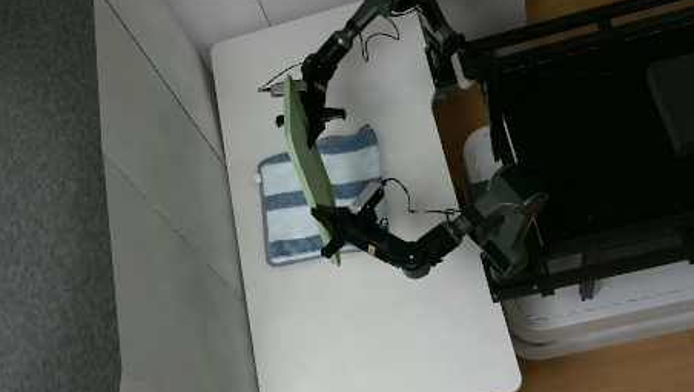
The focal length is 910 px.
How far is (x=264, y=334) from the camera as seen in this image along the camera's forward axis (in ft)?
7.551

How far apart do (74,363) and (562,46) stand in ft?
6.458

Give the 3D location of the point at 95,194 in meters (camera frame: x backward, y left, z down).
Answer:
(-3.453, 0.968, -0.005)

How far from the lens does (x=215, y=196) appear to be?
2344mm

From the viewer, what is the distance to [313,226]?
2.384 meters

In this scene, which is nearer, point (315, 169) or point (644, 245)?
point (315, 169)

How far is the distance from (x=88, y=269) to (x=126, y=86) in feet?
5.461

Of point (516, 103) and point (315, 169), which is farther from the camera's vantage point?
point (516, 103)

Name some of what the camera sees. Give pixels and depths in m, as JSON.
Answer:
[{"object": "green tray", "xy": [294, 114], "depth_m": 1.951}]

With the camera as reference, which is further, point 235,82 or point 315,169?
point 235,82

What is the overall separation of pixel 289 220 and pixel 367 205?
666 millimetres

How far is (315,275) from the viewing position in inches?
92.12

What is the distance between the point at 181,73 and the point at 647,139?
3.869 feet

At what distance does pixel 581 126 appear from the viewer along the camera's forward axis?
2344 mm

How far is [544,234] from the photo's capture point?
2.248 metres

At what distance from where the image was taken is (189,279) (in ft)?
6.318

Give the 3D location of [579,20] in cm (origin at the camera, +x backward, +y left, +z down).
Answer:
(-244.1, -60.8, -46.1)

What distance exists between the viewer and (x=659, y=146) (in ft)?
7.493
